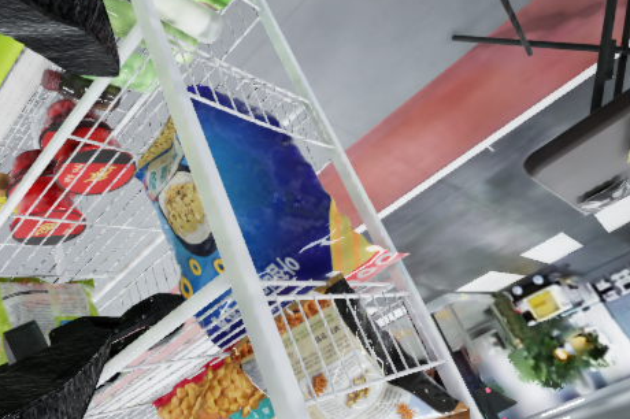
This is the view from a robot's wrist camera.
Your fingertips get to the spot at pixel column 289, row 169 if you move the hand 2.6 centimeters to the right, 4.2 centimeters up and 31.1 centimeters forward.
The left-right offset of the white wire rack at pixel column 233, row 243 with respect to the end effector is 0.9 centimeters to the right.
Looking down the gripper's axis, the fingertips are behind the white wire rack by 13.8 centimeters.
